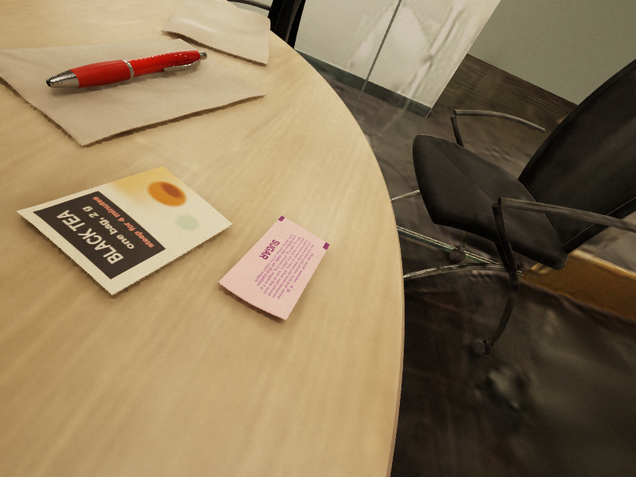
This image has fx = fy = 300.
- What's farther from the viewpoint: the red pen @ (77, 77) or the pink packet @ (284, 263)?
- the red pen
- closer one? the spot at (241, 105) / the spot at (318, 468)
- the spot at (318, 468)
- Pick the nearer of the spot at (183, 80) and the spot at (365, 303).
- the spot at (365, 303)
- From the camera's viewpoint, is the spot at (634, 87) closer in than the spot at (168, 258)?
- no
